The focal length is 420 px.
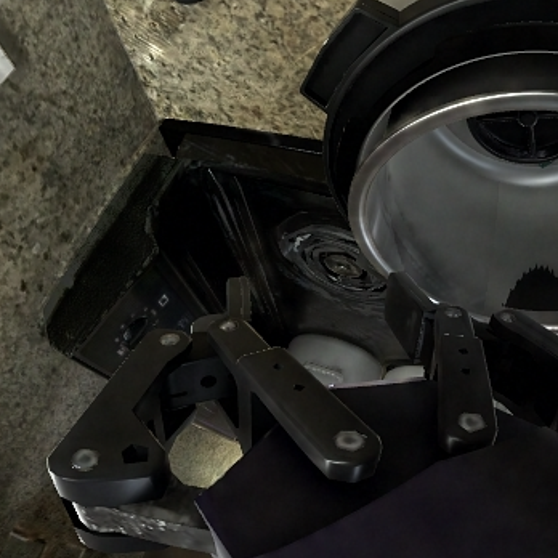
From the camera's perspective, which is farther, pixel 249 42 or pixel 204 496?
pixel 249 42

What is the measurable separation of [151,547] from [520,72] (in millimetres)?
191

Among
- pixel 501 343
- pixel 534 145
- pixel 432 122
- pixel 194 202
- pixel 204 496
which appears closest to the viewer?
pixel 204 496

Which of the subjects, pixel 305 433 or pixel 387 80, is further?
pixel 387 80

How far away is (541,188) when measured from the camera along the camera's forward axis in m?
0.29

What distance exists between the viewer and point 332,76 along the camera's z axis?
0.569 ft

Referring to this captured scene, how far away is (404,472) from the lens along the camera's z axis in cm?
7.2

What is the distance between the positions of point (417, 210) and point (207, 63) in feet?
0.99

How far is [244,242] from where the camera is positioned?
2.174 feet

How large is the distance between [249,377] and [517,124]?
0.26m

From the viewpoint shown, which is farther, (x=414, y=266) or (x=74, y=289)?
(x=74, y=289)

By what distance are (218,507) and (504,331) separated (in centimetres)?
9.9

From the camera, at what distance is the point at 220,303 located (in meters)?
0.75

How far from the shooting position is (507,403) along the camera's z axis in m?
0.12

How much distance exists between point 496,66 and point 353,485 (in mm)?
159

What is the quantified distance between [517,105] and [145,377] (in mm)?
144

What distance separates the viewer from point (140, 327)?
1.549 feet

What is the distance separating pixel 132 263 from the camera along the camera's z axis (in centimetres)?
45.0

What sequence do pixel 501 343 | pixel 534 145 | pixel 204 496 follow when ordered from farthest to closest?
pixel 534 145
pixel 501 343
pixel 204 496

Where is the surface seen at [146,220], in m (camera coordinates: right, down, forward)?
(-0.155, -0.068, 0.474)

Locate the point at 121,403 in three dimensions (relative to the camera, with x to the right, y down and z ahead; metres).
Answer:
(-0.034, 0.028, 0.086)

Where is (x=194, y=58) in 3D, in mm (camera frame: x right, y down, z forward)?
(-93, -251, 427)

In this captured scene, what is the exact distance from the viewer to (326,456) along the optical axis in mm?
69
